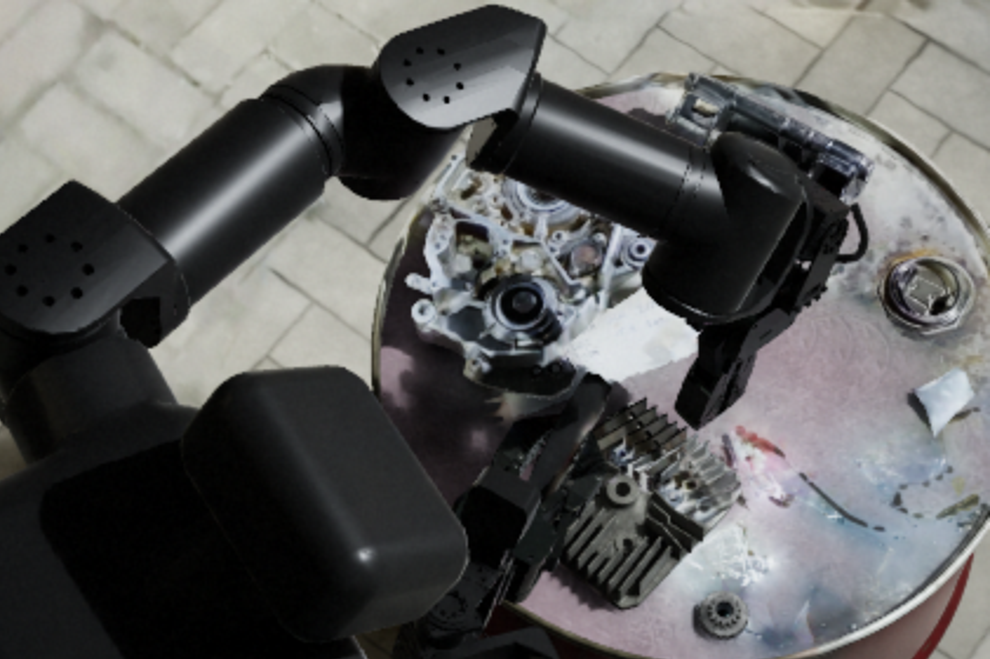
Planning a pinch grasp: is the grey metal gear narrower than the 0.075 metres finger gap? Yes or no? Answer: yes
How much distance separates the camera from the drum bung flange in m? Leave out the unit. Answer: 1.88
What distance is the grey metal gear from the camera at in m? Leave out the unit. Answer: 1.76
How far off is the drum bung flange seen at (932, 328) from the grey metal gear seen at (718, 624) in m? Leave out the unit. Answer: 0.34
